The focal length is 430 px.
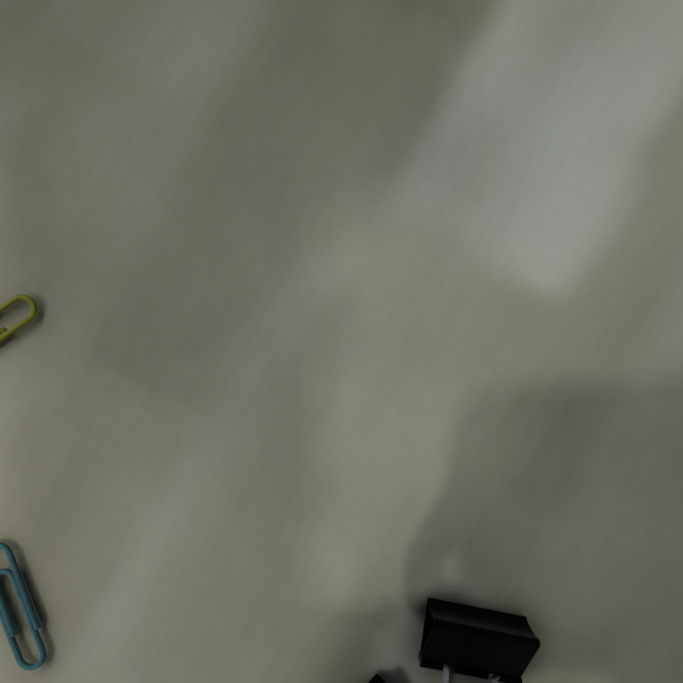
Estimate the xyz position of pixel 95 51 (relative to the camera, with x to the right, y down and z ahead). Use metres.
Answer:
(-0.061, -0.072, 0.122)

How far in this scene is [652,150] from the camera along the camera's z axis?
0.370 ft

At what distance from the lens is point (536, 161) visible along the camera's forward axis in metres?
0.11

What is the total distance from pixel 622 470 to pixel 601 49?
0.11 metres

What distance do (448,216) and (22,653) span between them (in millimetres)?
155

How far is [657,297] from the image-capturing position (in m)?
0.11

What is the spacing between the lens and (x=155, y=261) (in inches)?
4.54

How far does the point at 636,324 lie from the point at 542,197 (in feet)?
0.13

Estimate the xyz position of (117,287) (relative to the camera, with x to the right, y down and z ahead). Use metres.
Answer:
(-0.056, -0.012, 0.115)

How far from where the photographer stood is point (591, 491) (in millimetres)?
104

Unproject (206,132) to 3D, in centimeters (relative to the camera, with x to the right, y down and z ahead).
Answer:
(-3.3, -5.2, 11.8)

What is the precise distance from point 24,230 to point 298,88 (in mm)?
78

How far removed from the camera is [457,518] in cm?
10.4

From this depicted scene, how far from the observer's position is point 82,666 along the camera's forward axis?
0.10 m

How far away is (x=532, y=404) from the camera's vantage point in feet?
0.35

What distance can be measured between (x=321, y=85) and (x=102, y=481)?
0.12 meters

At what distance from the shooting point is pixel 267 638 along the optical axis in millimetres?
103

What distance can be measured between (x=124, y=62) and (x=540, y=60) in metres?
0.11
